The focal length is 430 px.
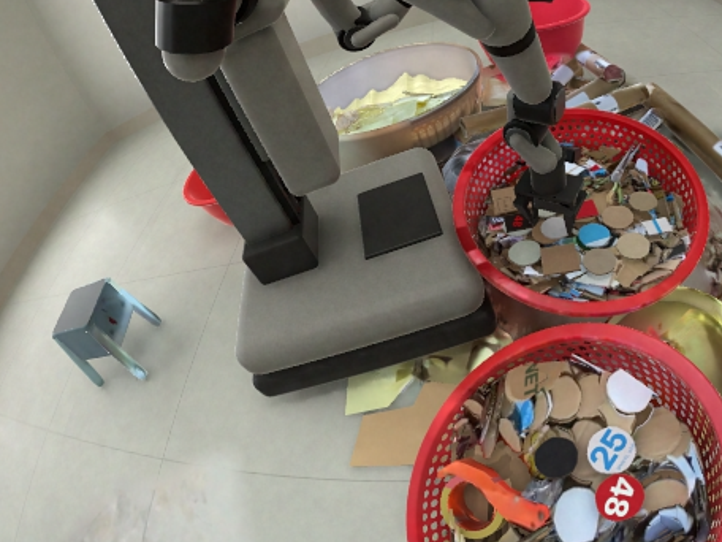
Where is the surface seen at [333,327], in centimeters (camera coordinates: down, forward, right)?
(9.5, 72.9, -4.7)

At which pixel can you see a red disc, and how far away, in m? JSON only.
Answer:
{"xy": [621, 500], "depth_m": 0.363}

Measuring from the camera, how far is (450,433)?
60.4cm

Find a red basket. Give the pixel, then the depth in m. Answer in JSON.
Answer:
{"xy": [691, 377], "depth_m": 0.352}

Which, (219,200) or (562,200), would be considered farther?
(219,200)

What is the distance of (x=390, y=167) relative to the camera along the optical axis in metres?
0.960

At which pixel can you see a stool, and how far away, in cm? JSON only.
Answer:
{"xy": [84, 336], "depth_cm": 98.0}

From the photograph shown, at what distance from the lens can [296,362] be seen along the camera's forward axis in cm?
76.8

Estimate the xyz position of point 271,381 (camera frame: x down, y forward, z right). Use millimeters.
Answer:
(211, 810, -174)

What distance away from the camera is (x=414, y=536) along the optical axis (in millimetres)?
531

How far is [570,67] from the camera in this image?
104.8 centimetres

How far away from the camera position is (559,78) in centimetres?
104.1

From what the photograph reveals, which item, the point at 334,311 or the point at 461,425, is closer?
the point at 461,425

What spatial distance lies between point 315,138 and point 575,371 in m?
0.491

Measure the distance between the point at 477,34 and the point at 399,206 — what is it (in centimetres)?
50.0

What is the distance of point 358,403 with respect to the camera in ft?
2.678

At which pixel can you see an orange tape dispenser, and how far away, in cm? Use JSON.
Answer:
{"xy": [505, 500], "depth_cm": 45.8}

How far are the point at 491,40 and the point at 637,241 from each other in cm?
45.3

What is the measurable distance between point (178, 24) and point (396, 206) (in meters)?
0.553

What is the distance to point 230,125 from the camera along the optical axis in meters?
0.633

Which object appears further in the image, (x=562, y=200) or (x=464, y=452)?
(x=562, y=200)
